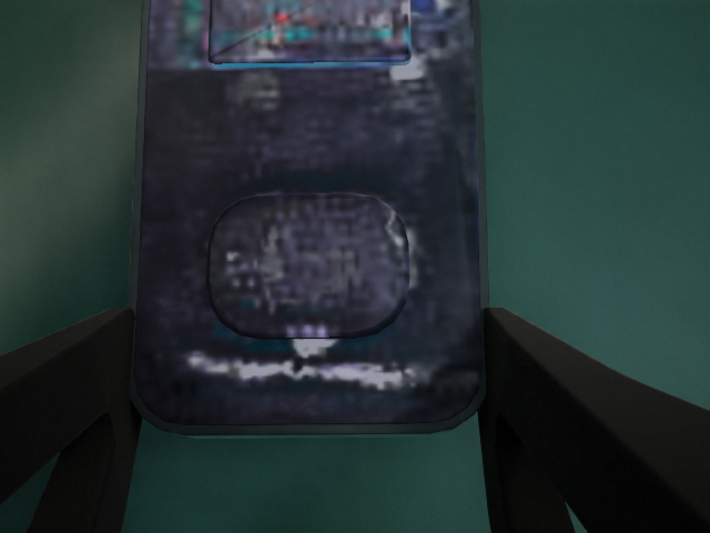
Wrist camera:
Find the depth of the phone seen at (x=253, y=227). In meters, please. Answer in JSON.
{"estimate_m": 0.106}
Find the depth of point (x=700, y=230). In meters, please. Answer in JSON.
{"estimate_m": 0.165}
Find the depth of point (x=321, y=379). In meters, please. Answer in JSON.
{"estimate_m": 0.104}
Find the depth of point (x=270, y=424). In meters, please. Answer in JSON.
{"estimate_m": 0.102}
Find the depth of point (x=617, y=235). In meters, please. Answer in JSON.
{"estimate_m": 0.165}
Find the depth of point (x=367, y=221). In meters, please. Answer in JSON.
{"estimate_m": 0.106}
